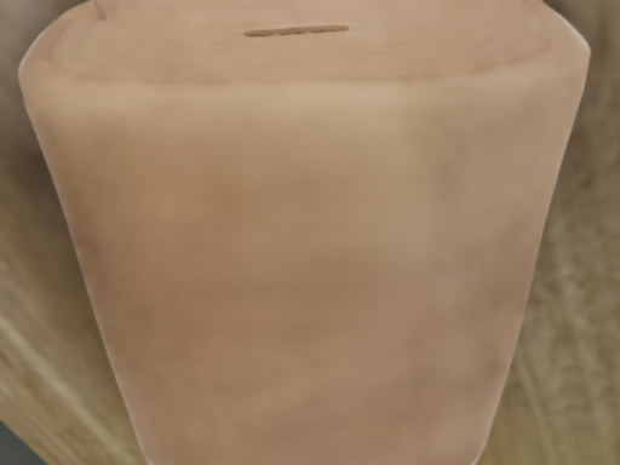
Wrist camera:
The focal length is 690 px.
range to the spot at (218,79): 0.07 meters.
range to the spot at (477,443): 0.11 meters.
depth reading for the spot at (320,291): 0.08 meters.
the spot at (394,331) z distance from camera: 0.09 meters.
